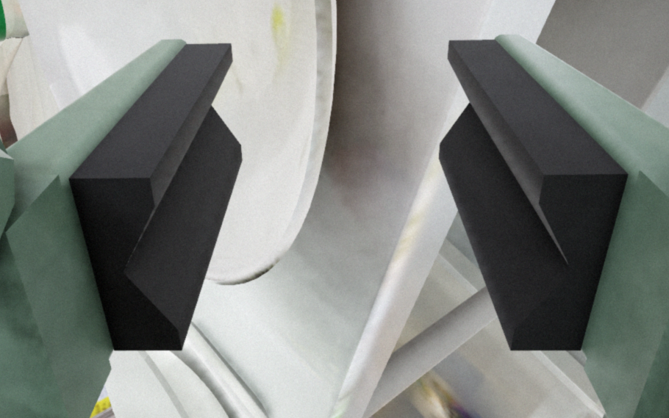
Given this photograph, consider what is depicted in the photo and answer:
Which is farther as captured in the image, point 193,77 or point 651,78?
point 651,78

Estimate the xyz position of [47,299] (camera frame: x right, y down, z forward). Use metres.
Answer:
(-0.024, 0.008, 0.049)

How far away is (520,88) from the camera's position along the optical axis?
0.074 meters

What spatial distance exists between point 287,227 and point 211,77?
0.330 ft

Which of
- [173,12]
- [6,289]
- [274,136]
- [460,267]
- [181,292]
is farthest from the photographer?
[460,267]

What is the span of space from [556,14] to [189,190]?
2.546 feet

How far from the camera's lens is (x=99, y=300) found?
60 mm

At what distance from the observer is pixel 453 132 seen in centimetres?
10.1

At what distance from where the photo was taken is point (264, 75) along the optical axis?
9.53 inches

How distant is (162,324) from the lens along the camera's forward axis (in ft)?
0.202

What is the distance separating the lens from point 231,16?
24.5cm

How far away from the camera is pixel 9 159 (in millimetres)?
45

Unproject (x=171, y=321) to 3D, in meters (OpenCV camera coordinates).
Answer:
(-0.017, 0.012, 0.062)

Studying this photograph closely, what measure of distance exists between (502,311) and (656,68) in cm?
73.5

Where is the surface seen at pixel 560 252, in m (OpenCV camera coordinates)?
(0.023, 0.004, 0.061)

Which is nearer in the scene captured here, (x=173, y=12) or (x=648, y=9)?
(x=173, y=12)

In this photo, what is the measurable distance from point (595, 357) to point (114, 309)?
50 millimetres

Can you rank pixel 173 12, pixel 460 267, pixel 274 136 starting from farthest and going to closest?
pixel 460 267
pixel 173 12
pixel 274 136

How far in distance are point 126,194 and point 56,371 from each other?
1.7 cm

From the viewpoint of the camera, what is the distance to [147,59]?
0.084 metres

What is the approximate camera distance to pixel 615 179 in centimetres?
5.3

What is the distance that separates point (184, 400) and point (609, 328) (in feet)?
0.988

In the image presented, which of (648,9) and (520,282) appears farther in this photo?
(648,9)
